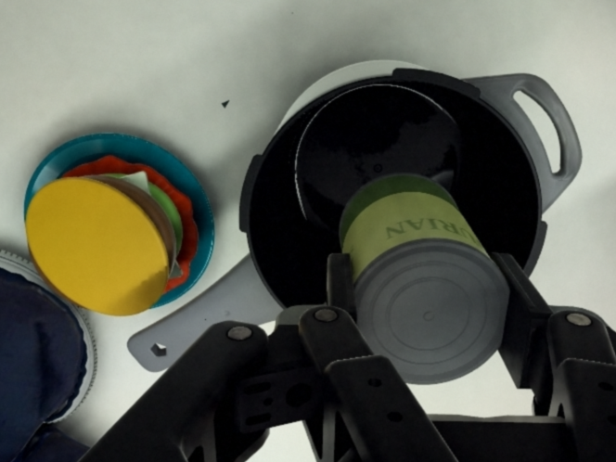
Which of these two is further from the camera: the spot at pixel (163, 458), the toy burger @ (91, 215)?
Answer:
the toy burger @ (91, 215)
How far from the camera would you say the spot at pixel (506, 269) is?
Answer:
approx. 15.5 cm
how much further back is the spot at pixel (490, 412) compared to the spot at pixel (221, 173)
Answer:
approx. 5.2 cm
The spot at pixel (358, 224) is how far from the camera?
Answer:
approx. 17.9 cm
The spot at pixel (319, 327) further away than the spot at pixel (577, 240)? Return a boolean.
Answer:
false
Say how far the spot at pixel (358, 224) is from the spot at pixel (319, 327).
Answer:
approx. 6.2 cm
